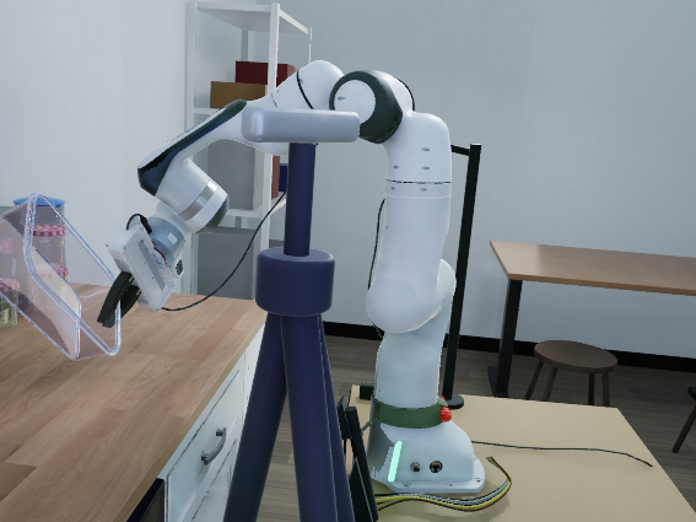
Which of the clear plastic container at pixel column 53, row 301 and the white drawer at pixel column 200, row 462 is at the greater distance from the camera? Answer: the white drawer
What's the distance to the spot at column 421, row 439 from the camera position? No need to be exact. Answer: 1.2 m
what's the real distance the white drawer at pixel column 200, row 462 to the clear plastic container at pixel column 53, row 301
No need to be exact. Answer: 0.4 m
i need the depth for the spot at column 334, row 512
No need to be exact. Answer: 0.6 m
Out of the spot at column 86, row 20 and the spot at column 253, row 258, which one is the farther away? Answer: the spot at column 253, row 258
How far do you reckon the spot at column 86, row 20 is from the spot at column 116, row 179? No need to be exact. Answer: 0.5 m
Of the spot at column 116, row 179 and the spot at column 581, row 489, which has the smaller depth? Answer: the spot at column 581, row 489
